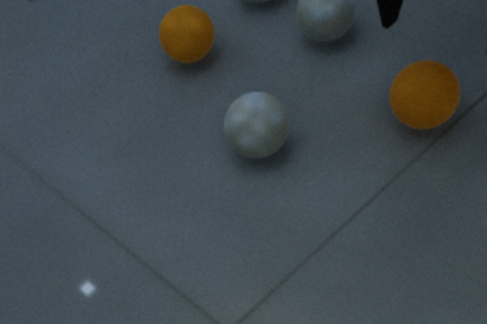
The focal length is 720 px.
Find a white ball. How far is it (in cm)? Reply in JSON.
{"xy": [248, 134], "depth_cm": 43.3}
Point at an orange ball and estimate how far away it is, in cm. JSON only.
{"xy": [433, 98], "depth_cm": 41.4}
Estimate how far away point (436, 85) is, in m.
0.413
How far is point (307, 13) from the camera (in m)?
0.493
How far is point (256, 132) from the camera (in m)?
0.432
